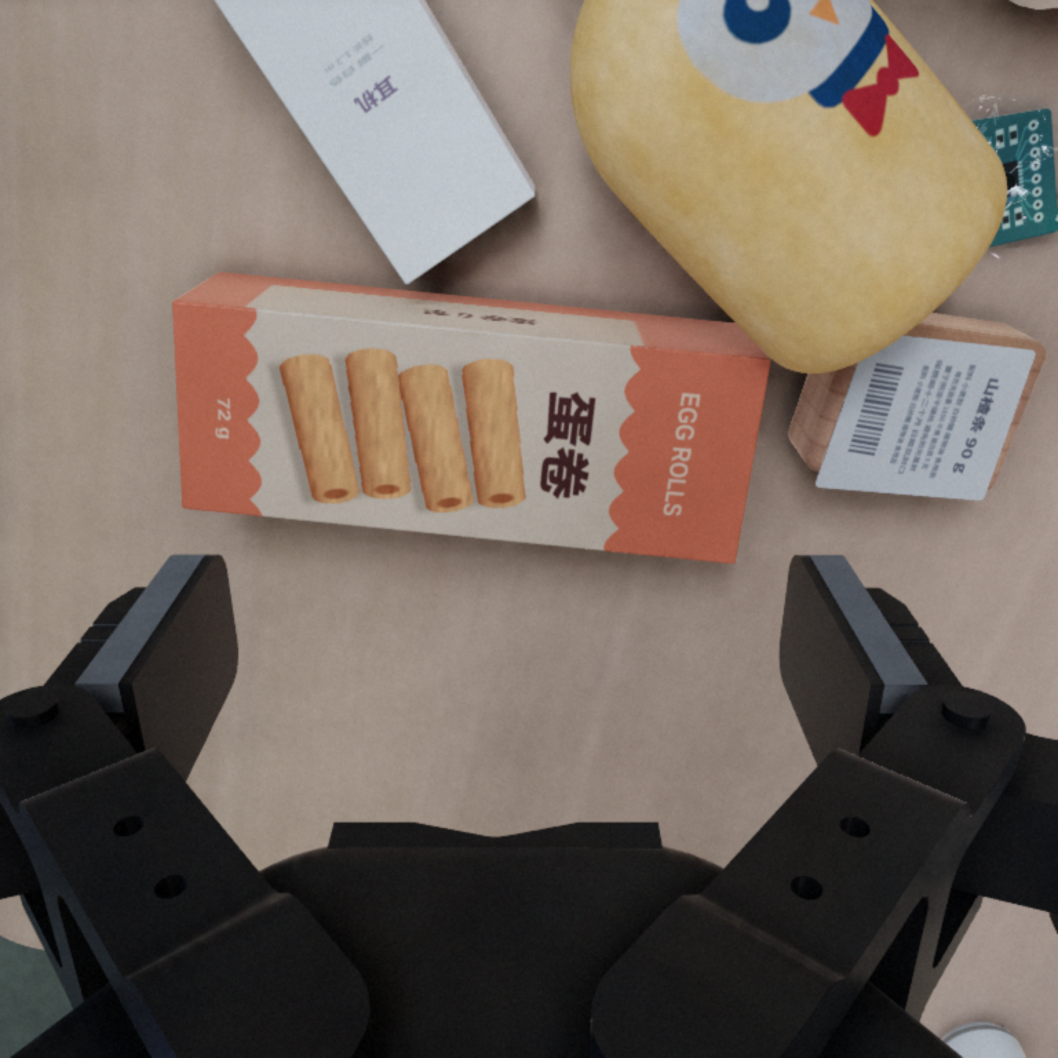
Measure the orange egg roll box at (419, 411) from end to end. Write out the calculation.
Actual span ~ 22.0 cm
Edge pixels: (176, 387), (755, 445)
Apparent span = sqrt((755 - 176)**2 + (445 - 387)**2) = 582 px
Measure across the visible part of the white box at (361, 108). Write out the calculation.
Actual span ~ 6.1 cm
Edge pixels: (310, 143), (453, 47)
Apparent span = sqrt((453 - 310)**2 + (143 - 47)**2) = 172 px
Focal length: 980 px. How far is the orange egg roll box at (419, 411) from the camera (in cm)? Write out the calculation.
Depth = focal length * actual span / apparent span = 980 * 22.0 / 582 = 37.0 cm
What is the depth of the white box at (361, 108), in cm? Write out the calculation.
Depth = focal length * actual span / apparent span = 980 * 6.1 / 172 = 34.8 cm
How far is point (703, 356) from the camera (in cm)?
36.1
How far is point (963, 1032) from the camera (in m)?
0.584
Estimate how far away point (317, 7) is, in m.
0.335
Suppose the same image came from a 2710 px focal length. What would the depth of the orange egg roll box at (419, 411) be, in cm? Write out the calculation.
Depth = focal length * actual span / apparent span = 2710 * 22.0 / 582 = 102.4 cm
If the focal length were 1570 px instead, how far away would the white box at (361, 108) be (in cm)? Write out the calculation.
Depth = focal length * actual span / apparent span = 1570 * 6.1 / 172 = 55.7 cm
